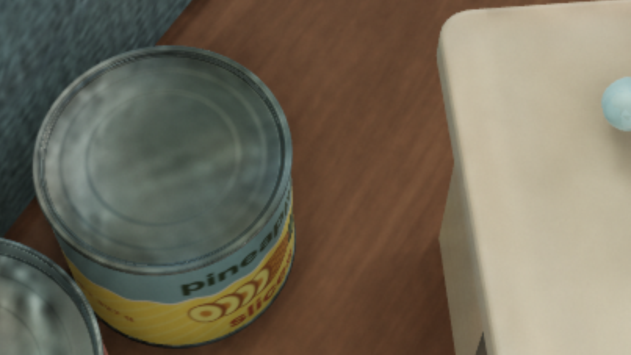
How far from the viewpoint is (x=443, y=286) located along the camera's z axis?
0.349 metres

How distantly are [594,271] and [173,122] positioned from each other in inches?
4.72

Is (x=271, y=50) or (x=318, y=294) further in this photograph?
(x=271, y=50)

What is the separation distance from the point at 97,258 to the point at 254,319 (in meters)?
0.062

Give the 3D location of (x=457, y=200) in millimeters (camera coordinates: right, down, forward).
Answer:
(36, 6, 313)

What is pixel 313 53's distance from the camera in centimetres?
38.5

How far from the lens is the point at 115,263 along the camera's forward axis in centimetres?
29.5

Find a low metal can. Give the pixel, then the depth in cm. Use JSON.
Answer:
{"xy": [126, 136], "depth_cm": 31.3}

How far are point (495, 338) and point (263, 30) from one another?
0.178 m

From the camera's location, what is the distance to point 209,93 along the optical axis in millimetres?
318

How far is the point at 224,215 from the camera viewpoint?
0.302 m

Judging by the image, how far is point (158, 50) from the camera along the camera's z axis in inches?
12.70

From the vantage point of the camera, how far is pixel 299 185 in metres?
0.364

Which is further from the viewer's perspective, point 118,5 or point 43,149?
point 118,5

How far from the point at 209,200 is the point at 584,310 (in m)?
0.103

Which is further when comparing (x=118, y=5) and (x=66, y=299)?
(x=118, y=5)

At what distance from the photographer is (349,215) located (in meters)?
0.359

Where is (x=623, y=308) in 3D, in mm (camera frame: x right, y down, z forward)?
(58, 25, 238)
